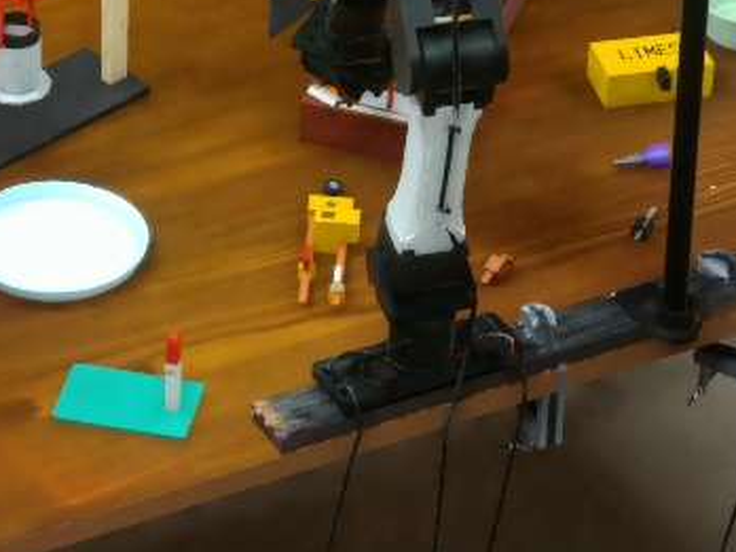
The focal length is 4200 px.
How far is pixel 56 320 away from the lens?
13.243 ft

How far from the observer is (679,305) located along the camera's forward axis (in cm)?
402.0

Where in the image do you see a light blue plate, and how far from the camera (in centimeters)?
(13, 252), 411.6 centimeters

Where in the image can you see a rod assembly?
(328,233)

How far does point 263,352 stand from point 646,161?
0.503 metres

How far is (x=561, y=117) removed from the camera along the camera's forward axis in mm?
4358

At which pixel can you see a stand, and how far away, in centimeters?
[83,83], 434.8 centimeters

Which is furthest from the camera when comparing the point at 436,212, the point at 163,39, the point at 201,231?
the point at 163,39

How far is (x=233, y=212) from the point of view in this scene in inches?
165.12

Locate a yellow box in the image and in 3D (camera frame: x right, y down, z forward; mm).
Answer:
[648,58], at (292, -227, 4382)

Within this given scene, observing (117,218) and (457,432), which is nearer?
(117,218)

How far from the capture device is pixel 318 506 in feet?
16.510

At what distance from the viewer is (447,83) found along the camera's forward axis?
369.1 cm

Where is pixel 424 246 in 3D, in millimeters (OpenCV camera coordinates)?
(51, -27, 3854)

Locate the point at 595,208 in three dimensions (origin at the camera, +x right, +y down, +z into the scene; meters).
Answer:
(0.229, -0.068, 4.229)

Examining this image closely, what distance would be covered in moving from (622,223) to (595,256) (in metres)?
0.067

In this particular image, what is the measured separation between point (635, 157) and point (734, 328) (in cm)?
26.2

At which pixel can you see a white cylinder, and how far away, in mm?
(17, 37), 4099 mm

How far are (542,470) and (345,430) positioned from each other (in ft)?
4.005

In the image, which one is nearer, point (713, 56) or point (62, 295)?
point (62, 295)

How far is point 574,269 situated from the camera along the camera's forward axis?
4.143 m

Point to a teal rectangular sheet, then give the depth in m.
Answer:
(117, 392), 3.943 m

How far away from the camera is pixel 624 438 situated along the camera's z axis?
516.5 centimetres
